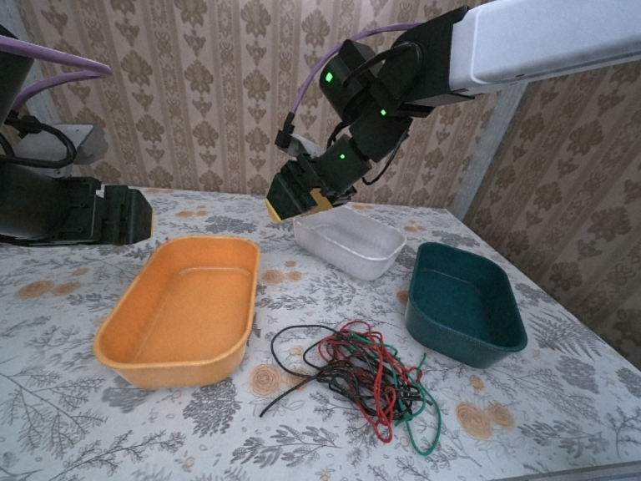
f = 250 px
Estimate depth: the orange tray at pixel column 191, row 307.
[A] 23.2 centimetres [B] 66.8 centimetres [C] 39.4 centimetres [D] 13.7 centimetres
C
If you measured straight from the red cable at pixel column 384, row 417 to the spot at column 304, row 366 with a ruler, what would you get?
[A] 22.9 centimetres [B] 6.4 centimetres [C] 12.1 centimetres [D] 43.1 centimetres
C
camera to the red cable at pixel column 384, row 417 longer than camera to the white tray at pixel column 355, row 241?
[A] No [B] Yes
A
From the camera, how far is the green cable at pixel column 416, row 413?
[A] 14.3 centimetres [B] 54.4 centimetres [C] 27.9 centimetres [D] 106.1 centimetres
C
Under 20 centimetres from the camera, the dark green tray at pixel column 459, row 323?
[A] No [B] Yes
A
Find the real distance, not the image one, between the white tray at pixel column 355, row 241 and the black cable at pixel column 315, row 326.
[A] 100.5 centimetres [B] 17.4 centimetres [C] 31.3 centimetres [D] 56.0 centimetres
C
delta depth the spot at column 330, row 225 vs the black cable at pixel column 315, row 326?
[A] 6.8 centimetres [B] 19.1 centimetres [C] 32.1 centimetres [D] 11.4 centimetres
C
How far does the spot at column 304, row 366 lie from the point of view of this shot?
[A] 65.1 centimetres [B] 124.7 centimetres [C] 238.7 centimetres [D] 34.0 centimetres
D
